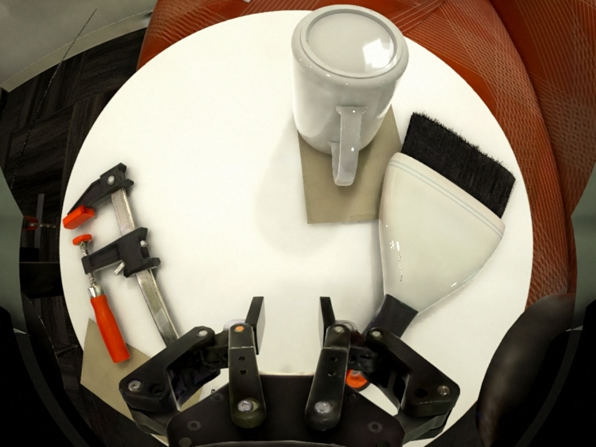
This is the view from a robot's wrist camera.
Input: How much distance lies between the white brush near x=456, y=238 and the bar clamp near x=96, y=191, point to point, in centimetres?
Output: 38.5 centimetres
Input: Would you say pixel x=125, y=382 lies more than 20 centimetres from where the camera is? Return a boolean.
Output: false
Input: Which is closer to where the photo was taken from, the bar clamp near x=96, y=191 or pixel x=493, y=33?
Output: the bar clamp near x=96, y=191
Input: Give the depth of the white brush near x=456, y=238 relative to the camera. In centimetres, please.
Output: 23.8 centimetres
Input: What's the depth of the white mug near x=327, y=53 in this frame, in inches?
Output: 6.5 inches
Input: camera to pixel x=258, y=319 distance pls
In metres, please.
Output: 0.152 metres
